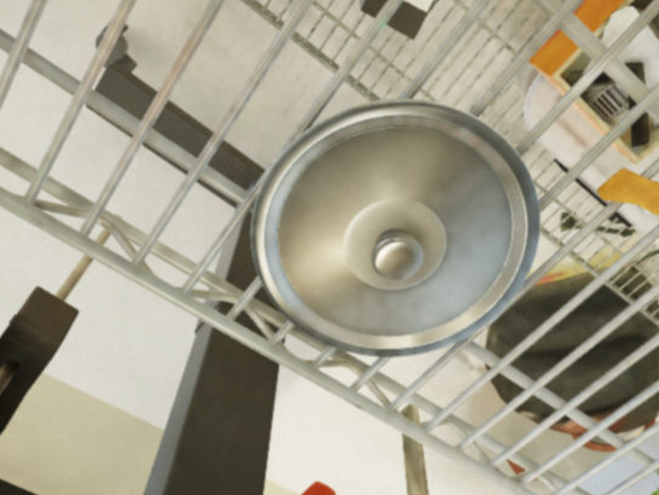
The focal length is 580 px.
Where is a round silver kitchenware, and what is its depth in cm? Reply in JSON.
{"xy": [361, 243], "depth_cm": 19.9}
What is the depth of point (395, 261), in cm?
19.1
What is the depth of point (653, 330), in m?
1.000
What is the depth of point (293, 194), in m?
0.191
